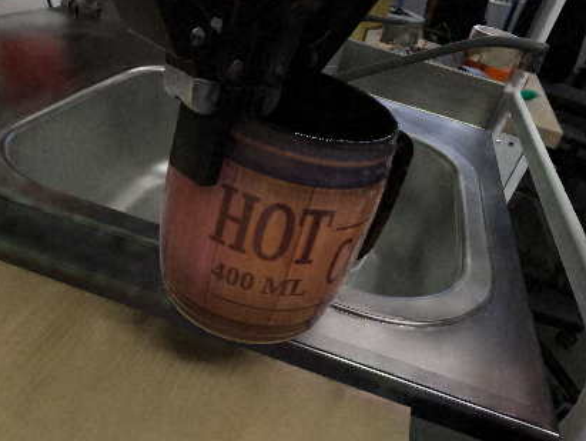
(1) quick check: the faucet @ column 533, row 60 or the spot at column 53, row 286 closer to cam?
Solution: the spot at column 53, row 286
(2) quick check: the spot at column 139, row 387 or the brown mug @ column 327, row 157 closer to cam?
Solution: the brown mug @ column 327, row 157
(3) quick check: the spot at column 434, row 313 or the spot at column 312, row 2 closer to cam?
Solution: the spot at column 312, row 2
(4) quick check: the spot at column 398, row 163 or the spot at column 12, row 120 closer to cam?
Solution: the spot at column 398, row 163
